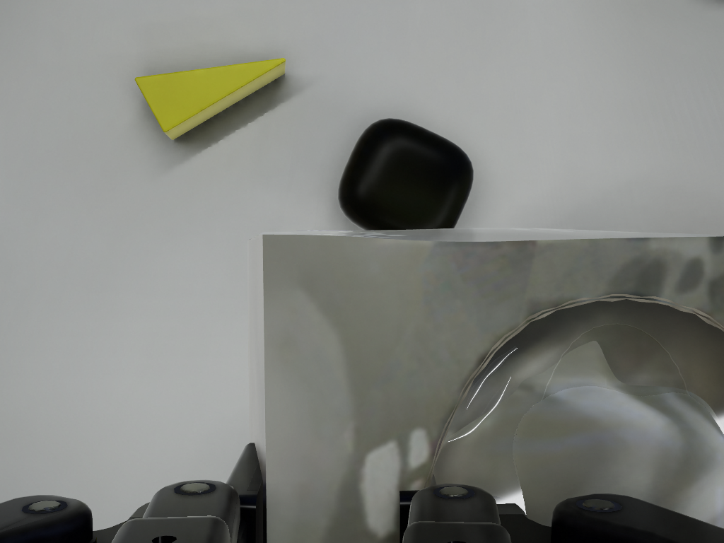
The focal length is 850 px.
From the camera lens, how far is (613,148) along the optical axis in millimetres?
402

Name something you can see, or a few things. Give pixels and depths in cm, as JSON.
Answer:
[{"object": "yellow block", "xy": [196, 104], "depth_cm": 35.3}]

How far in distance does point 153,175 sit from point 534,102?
0.18 m

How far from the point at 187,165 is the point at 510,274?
275mm

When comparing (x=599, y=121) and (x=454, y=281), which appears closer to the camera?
(x=454, y=281)

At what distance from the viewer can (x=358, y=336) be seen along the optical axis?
12.7 cm

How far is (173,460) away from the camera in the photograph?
38.6 centimetres

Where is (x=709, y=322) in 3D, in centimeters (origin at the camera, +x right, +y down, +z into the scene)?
(5.4, 0.8, 13.2)

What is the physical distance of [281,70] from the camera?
37.1cm

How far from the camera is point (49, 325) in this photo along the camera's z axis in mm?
378

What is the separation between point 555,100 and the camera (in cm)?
39.8

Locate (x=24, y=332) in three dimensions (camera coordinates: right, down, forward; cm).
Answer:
(-15.0, 2.7, 37.7)

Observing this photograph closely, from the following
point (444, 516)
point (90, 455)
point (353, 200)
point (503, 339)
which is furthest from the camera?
point (90, 455)

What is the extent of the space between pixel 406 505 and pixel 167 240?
0.910 feet

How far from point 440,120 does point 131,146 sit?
0.461 ft

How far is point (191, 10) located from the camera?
379 millimetres

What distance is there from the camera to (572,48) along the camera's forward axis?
0.40m

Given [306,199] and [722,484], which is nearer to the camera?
[722,484]
